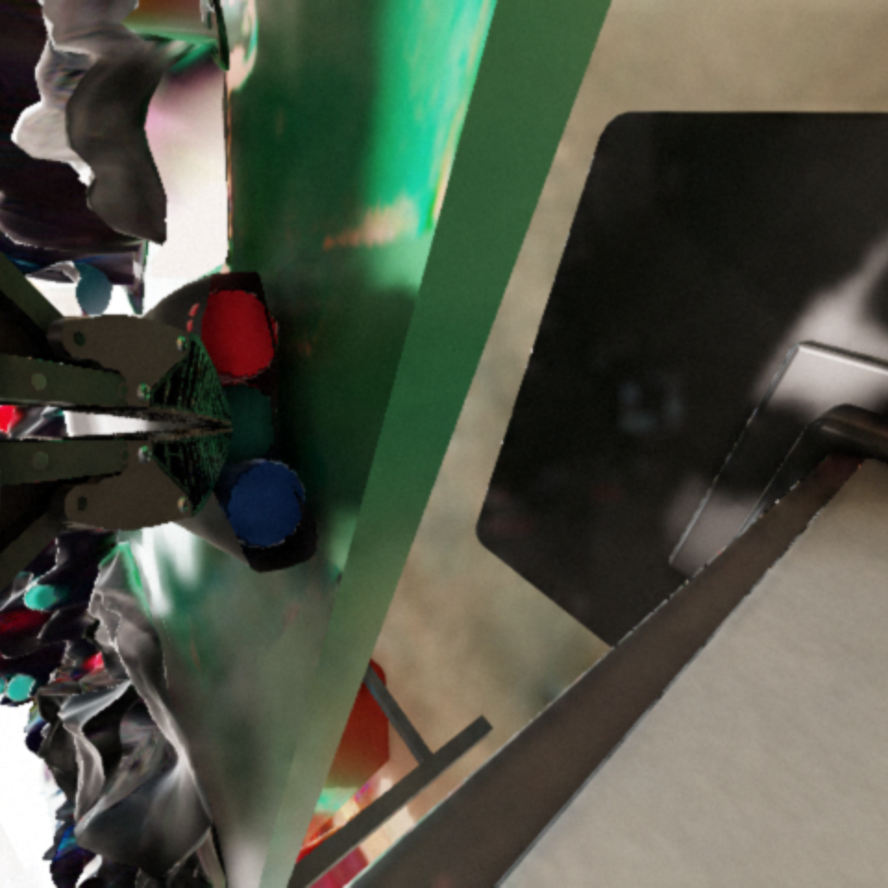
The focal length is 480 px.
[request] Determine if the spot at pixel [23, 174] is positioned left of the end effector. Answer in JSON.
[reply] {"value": true}
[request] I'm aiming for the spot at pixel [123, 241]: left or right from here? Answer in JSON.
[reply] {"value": "left"}
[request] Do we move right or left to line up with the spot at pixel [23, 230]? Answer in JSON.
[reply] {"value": "left"}
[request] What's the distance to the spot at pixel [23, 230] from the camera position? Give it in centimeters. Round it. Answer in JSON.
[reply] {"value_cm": 29}
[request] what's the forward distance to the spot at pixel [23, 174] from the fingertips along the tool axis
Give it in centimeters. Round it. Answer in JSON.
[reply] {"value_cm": 5}
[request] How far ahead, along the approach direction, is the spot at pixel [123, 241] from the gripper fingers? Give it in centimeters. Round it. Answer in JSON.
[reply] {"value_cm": 11}
